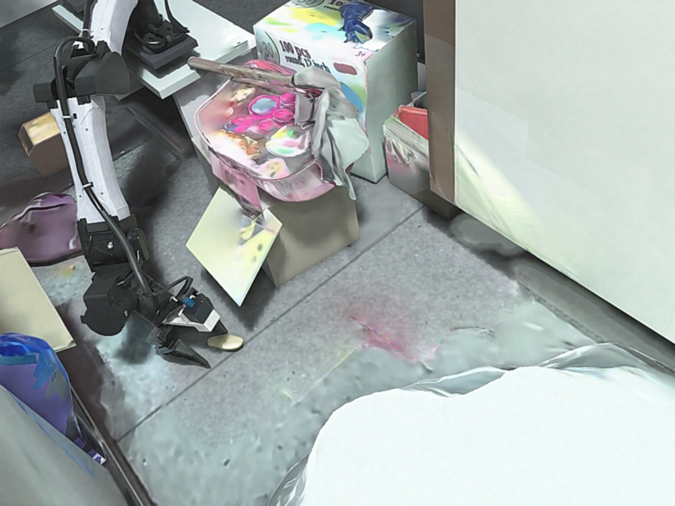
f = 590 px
What's the distance to the long narrow bar at (270, 77) from the camera position? A rough figure will do. Reply in plain English. -> From where the picture was taken, the long narrow bar at (270, 77) is about 100 centimetres away.
Determine whether the grey cloth at (345, 137) or the spot at pixel (364, 20) is closer to the camera. Reply in plain English. -> Depth-wise, of the grey cloth at (345, 137) and the spot at pixel (364, 20), the nearer is the grey cloth at (345, 137).
Need depth of the spot at pixel (320, 74) from the camera. A rough figure will do. Reply in plain English. -> In camera coordinates, the spot at pixel (320, 74) has a depth of 95 centimetres.
Can you see whether the spot at pixel (443, 444) or the spot at pixel (274, 15) is farther from the camera? Reply in plain English. -> When the spot at pixel (443, 444) and the spot at pixel (274, 15) are compared by camera distance, the farther is the spot at pixel (274, 15).
Let me know the depth of the spot at pixel (300, 256). A rough figure will do. Reply in plain English. -> Measured from the camera, the spot at pixel (300, 256) is 106 centimetres away.
Need depth of the spot at pixel (300, 235) from the camera. A rough figure will do. Reply in plain English. -> The range from the camera to the spot at pixel (300, 235) is 102 centimetres.
